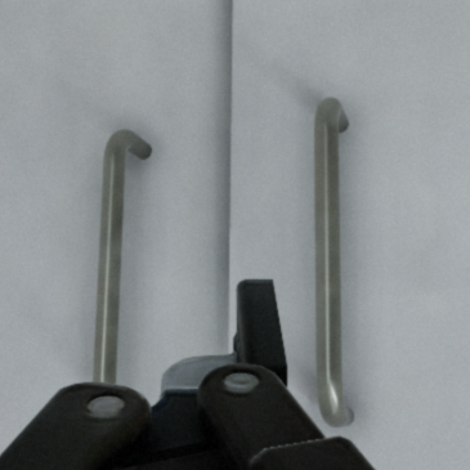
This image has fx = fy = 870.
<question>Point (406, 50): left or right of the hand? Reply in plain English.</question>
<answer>Relative to the end effector, point (406, 50) falls on the right.</answer>
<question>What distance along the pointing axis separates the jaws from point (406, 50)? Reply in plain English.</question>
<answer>In the pointing direction, the distance still to close between the jaws and point (406, 50) is 0.156 metres.</answer>
